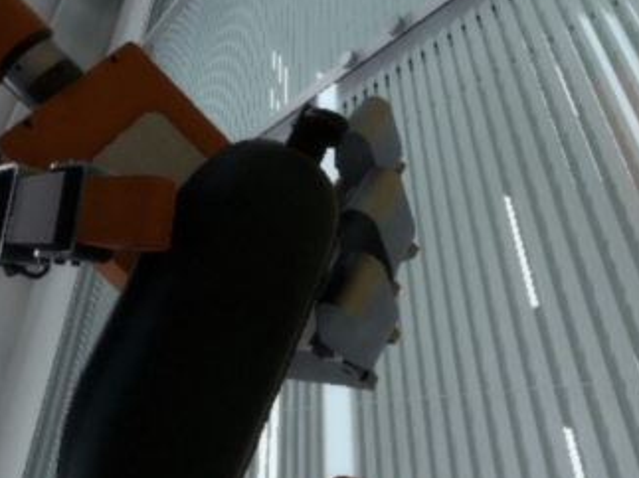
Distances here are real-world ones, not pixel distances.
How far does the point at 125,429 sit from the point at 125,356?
23 mm

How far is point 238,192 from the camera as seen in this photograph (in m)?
0.173

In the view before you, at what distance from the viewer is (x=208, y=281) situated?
0.165m

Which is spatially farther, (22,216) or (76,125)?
(76,125)

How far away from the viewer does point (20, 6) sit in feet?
0.799

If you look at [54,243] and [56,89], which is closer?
[54,243]

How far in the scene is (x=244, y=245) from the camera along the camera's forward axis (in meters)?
0.168

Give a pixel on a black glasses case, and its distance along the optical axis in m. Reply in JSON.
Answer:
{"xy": [260, 239], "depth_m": 0.170}

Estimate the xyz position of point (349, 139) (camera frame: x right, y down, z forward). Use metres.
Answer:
(0.011, -0.047, 0.230)

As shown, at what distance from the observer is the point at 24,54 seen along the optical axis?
0.799 ft

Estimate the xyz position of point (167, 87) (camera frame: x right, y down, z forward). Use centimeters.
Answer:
(-10.0, -10.0, 30.2)

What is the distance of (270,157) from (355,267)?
5.7 centimetres

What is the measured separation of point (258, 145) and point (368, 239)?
0.063 meters

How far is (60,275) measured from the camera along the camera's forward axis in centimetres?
175.5

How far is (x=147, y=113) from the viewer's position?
0.937 feet

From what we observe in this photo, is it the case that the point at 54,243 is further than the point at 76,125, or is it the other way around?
the point at 76,125

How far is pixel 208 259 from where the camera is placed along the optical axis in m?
0.167
